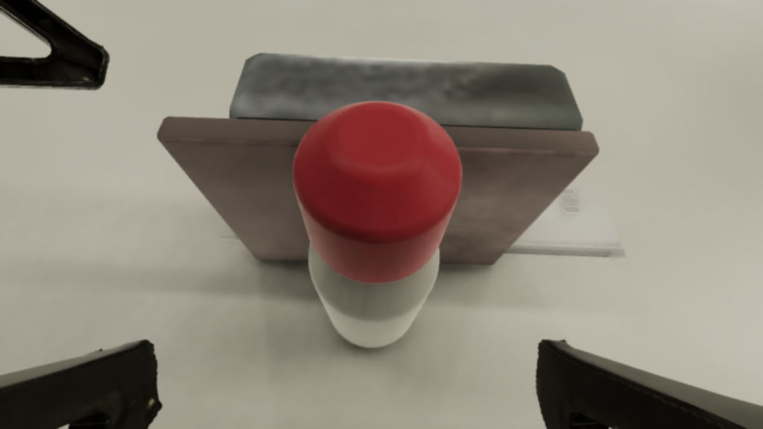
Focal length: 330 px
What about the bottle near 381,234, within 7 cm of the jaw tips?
yes
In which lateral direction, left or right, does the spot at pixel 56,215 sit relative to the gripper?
left
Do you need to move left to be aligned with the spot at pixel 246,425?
yes
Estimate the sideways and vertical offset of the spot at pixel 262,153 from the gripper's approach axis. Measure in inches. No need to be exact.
left: 2 in, up: 2 in
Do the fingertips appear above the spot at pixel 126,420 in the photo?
yes
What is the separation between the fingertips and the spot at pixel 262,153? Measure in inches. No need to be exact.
approximately 4 in
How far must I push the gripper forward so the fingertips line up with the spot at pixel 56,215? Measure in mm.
approximately 184 mm
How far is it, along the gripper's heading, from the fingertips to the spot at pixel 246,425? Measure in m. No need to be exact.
approximately 0.10 m
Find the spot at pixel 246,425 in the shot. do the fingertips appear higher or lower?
higher
